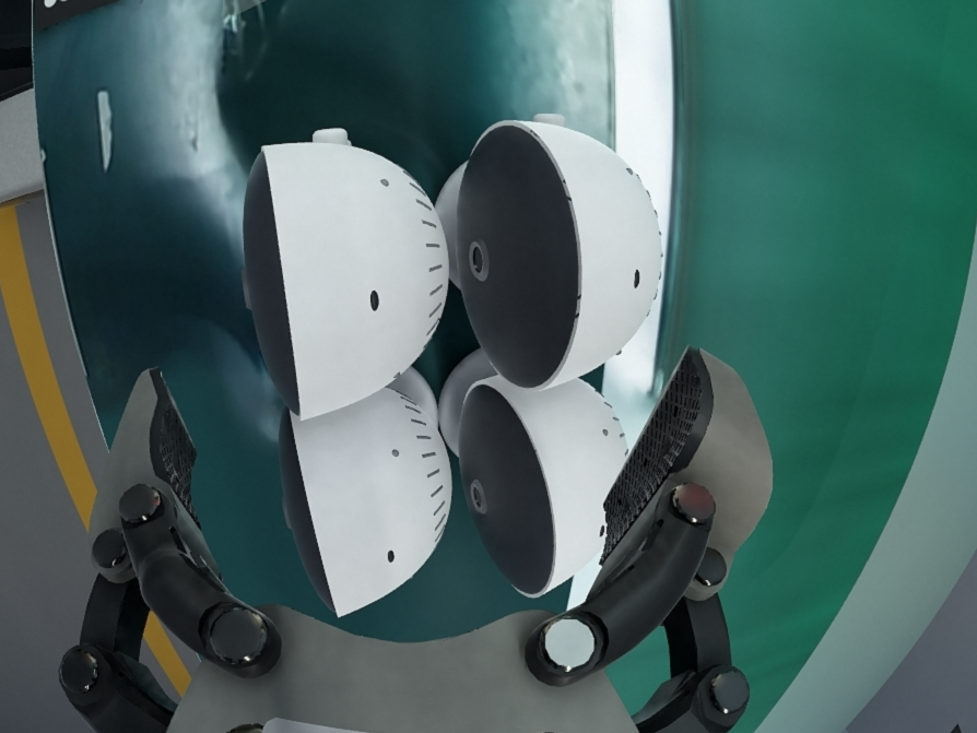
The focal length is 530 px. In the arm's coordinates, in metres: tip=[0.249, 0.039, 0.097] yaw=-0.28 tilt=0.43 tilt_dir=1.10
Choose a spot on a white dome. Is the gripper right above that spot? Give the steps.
White dome: at (328, 305)
Where the gripper would land: (403, 290)
Offset right in the picture ≈ -0.025 m
Offset up in the picture ≈ 0.000 m
Picture right, in the arm's axes = (cos(yaw), sin(yaw)) = (cos(-0.28), sin(-0.28)) = (0.961, -0.276)
Picture up, in the arm's axes = (-sin(yaw), cos(yaw)) = (0.276, 0.961)
Move = offset right × picture right + offset up × picture up = -0.025 × (0.961, -0.276) + 0.000 × (0.276, 0.961) = (-0.024, 0.007) m
Target = tip + move = (0.249, 0.039) + (-0.024, 0.007) = (0.225, 0.046) m
Distance to move = √((-0.024)² + 0.007²) = 0.025 m
Lined up (within 0.02 m)? 0.025 ≥ 0.02, so no
